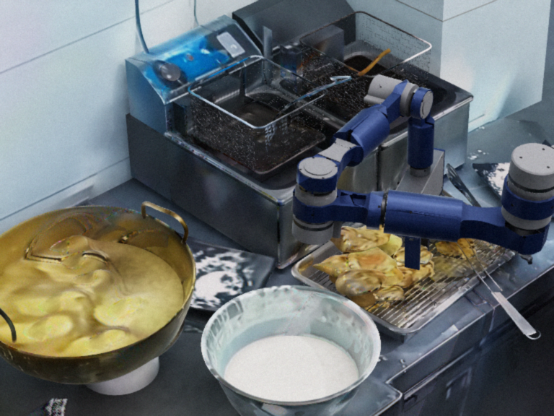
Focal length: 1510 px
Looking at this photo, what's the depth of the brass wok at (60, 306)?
I'd estimate 8.3 ft.
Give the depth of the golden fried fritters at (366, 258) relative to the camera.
Estimated at 9.0 ft.
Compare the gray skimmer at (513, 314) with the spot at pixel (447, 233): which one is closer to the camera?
That would be the spot at pixel (447, 233).
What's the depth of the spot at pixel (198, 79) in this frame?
9.7 ft or so.
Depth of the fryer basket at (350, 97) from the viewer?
Around 10.0 ft.
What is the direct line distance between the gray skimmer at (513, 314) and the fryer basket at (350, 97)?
About 2.0 ft, straight-line.
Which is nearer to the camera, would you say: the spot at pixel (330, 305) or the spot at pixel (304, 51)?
The spot at pixel (330, 305) is in front.
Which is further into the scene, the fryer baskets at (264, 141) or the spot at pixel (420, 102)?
It would be the fryer baskets at (264, 141).
